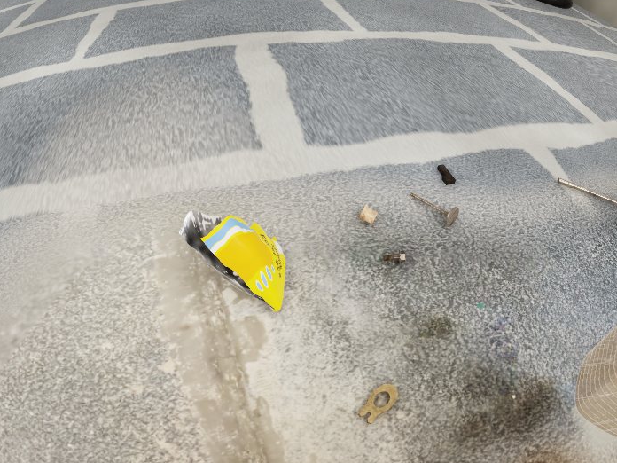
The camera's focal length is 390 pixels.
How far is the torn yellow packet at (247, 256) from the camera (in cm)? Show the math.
Real size ≈ 14.4 cm
Opposite edges: (187, 213), (284, 282)
Apparent size = √((284 − 187)² + (282 − 213)²) = 119 px
Distance from the camera = focal length × real size ÷ apparent size = 390 × 14.4 ÷ 119 = 47.2 cm
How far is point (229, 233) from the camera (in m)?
0.41
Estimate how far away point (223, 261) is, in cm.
41.9
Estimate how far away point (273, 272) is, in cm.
45.5
